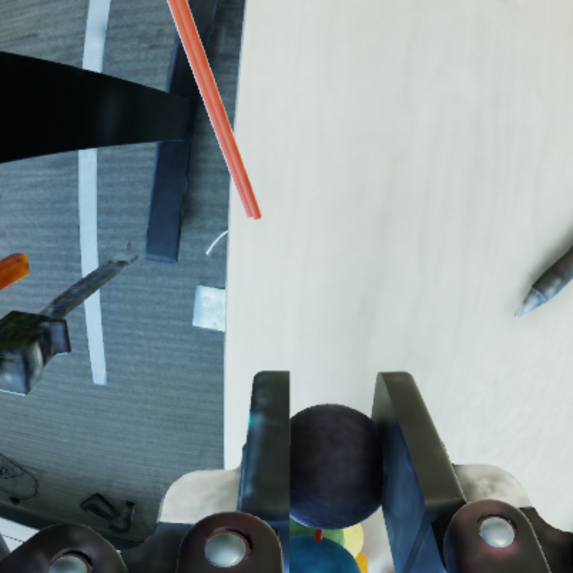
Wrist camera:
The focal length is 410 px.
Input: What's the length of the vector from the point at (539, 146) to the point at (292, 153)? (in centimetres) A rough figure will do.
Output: 9 centimetres
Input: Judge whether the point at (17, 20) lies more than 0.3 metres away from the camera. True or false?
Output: true
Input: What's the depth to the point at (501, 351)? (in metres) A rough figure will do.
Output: 0.15 metres
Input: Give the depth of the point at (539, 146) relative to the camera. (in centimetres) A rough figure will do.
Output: 12 centimetres
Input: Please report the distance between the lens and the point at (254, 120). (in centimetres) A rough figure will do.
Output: 12 centimetres
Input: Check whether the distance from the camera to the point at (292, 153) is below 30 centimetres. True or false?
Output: true
